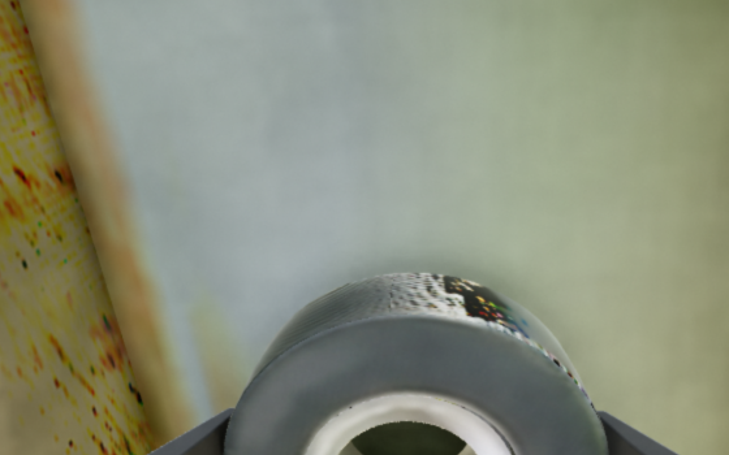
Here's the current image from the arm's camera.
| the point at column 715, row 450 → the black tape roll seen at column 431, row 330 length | 4.0 in. |
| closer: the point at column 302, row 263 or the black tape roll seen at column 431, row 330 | The black tape roll seen at column 431, row 330. |
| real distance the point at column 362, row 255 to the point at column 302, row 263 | 0.6 in. |
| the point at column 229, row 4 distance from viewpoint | 4.0 in. |
